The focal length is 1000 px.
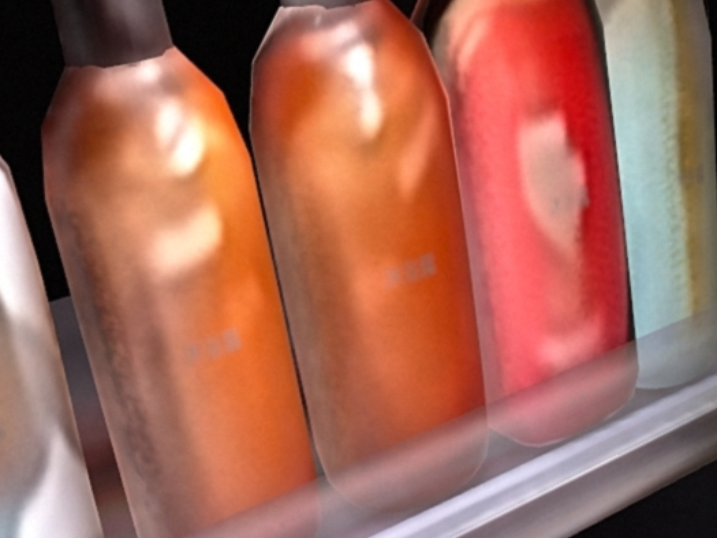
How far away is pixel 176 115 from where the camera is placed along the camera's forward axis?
0.308 meters

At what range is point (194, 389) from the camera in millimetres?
326

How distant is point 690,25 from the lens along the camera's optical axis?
39.6cm

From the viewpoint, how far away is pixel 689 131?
40.7 centimetres

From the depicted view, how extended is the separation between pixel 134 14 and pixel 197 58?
42.0 cm

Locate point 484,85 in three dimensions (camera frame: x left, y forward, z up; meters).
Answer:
(-0.045, 0.359, 0.066)

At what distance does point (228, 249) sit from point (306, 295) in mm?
47

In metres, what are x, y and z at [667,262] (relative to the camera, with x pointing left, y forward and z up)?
(-0.130, 0.421, 0.003)

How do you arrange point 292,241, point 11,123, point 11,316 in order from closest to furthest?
1. point 11,316
2. point 292,241
3. point 11,123

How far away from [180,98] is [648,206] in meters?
0.204

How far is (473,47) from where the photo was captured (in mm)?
357

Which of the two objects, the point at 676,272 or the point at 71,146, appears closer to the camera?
the point at 71,146

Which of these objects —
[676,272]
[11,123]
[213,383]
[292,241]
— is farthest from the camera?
[11,123]

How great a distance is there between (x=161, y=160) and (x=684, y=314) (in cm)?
24.2

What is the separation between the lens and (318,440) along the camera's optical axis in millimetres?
394

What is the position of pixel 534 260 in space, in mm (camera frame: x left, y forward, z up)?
(-67, 381, 3)

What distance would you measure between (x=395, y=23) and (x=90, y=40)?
102mm

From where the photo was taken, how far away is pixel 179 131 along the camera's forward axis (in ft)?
1.011

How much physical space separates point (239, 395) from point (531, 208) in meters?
0.130

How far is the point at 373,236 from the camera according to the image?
1.138ft

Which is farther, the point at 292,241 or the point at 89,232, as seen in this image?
the point at 292,241

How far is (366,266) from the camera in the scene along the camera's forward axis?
34.9cm
